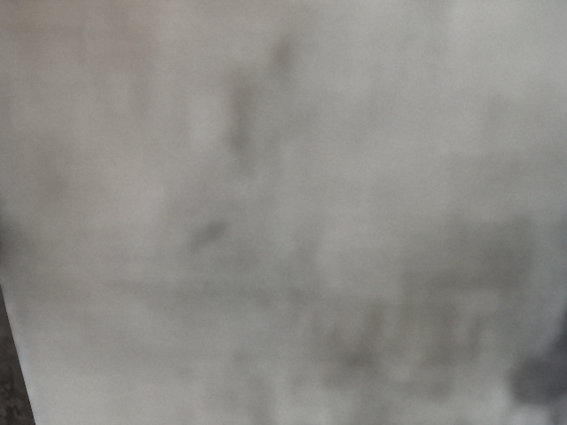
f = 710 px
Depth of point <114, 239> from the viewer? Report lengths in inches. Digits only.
3
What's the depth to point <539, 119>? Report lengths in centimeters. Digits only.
6
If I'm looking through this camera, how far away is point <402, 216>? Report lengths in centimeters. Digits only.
7
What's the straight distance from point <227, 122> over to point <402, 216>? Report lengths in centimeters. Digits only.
2
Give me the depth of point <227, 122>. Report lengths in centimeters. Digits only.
6
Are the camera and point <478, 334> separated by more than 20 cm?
No
